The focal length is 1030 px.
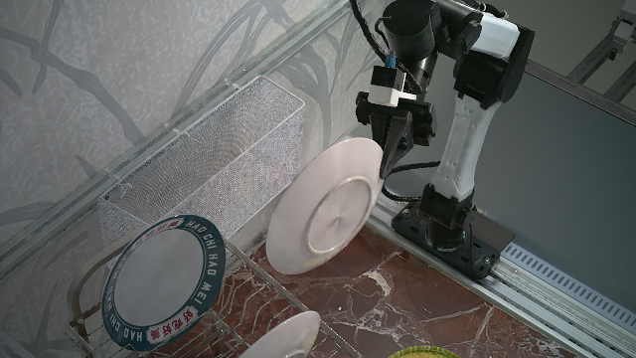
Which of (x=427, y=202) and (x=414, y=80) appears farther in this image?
(x=427, y=202)

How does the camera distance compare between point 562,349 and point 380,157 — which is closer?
point 380,157

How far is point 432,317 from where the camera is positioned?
1773 millimetres

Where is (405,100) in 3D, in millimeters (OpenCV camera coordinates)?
(113, -100, 1317)

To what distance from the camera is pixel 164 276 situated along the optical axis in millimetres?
1382

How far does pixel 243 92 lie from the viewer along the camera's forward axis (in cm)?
162.9

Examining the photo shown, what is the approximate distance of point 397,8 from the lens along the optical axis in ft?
4.293

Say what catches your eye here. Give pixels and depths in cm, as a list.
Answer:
- mesh basket (249,214): 165.8 cm
- white plate (302,239): 124.9 cm

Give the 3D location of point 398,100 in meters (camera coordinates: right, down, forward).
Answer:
(0.104, -0.100, 1.319)

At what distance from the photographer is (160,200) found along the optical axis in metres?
1.612

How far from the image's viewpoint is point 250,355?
118.3 centimetres

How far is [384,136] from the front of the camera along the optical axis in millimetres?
1316

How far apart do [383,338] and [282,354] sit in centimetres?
54.7

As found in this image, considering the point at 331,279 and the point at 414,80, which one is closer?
the point at 414,80

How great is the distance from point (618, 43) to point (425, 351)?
81.5 cm

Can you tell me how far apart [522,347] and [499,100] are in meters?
0.428

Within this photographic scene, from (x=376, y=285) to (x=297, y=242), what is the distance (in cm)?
59.7

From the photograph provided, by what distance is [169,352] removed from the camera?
1.715 m
